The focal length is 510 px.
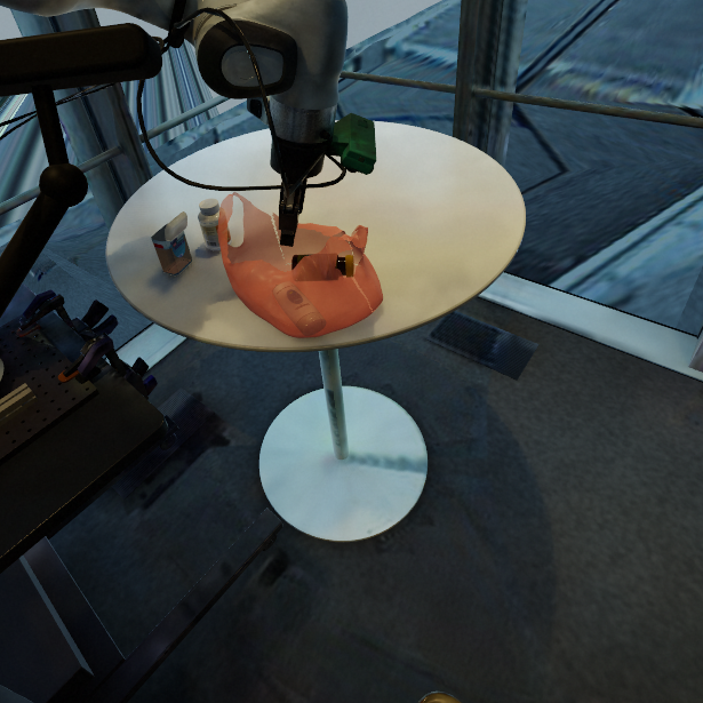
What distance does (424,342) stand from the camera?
222.4cm

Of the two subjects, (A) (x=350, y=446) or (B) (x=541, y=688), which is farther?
(A) (x=350, y=446)

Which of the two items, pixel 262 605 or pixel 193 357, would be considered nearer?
pixel 262 605

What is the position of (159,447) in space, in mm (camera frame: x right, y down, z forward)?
(-740, 352, 1941)

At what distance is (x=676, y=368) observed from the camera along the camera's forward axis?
6.756ft

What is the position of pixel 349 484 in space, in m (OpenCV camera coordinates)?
(-0.020, 0.428, 1.806)

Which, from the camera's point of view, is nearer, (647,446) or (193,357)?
(647,446)

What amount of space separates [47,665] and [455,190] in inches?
58.58

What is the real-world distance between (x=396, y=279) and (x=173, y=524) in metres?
1.294

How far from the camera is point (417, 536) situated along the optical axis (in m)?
1.702

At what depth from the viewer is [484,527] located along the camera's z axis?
5.622 ft

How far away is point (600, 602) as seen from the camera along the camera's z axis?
1575mm

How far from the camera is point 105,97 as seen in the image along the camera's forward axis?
1.534 m

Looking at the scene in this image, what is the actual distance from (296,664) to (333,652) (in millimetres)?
102

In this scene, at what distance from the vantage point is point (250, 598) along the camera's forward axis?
1601mm

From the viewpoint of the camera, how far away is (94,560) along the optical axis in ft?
5.518

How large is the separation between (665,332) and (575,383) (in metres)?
0.477
